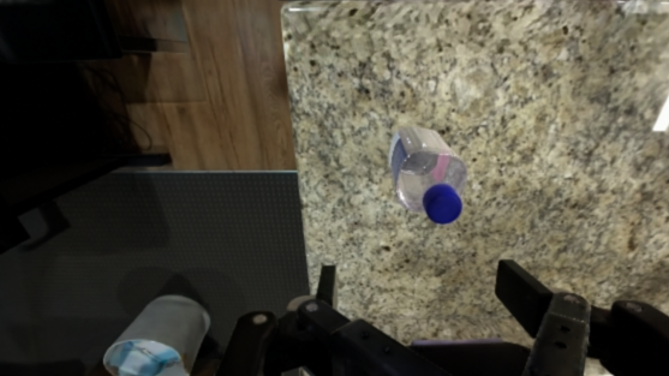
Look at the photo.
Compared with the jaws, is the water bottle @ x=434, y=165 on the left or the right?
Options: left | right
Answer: right
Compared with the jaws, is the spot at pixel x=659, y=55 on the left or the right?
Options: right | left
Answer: right
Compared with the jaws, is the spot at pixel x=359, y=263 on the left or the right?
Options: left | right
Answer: left
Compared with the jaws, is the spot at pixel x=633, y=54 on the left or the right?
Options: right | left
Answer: right
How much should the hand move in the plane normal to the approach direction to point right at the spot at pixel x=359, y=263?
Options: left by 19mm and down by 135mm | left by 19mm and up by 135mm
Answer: left by 19mm and down by 135mm
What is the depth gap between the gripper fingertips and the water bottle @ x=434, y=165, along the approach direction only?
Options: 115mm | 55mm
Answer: 115mm
